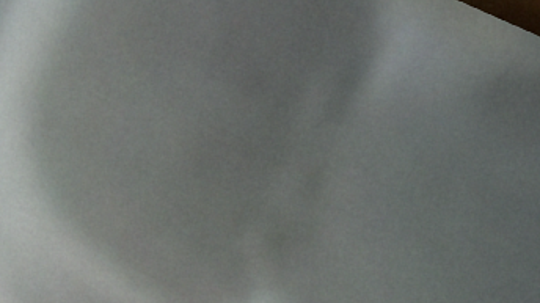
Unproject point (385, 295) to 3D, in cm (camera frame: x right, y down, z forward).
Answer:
(1.6, 1.9, 17.5)

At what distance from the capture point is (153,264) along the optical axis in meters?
0.183

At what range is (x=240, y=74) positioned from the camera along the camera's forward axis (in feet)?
0.572

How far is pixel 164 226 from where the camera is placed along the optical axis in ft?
0.596

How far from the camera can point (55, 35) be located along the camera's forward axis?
0.180 meters

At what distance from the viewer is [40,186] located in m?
0.185

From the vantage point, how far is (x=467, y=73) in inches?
6.54

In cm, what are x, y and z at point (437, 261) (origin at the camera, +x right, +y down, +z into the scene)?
(2.2, 1.5, 17.3)

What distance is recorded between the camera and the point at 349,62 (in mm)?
170

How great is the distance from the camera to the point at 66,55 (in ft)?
0.590

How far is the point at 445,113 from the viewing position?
16.8 centimetres

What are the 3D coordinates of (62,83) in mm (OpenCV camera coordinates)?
(-29, -10, 181)
